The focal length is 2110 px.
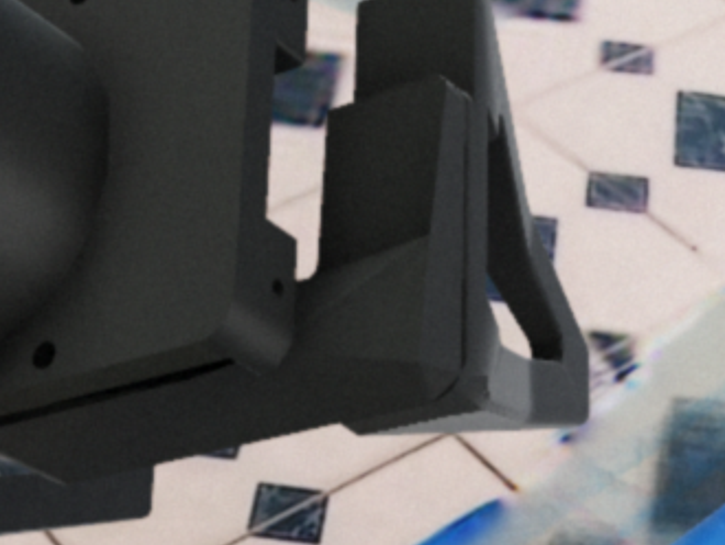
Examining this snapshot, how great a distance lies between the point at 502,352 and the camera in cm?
29.1

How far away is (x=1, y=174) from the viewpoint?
0.268 m

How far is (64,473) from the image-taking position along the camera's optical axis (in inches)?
11.80

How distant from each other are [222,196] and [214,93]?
0.054ft

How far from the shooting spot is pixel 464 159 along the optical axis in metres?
0.286

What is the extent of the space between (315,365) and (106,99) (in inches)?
1.92

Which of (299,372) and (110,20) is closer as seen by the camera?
(299,372)

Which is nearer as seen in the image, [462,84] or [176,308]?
[176,308]

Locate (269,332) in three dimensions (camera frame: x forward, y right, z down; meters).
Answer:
(0.267, -0.012, 0.008)

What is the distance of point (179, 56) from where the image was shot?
285 mm

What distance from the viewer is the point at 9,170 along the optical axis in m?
0.269

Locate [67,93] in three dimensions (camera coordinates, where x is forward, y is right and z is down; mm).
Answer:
(280, -39, -24)

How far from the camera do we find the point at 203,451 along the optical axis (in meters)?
0.291

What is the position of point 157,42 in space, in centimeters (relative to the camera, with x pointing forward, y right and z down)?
(28.8, -2.8, -3.1)

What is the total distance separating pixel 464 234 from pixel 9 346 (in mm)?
62

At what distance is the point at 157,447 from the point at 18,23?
61mm

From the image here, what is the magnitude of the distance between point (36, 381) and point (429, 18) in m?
0.077

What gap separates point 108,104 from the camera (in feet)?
0.946

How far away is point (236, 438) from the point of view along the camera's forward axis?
287 millimetres

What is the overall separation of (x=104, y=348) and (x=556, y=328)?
0.093 metres

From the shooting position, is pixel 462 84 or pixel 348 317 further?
pixel 462 84
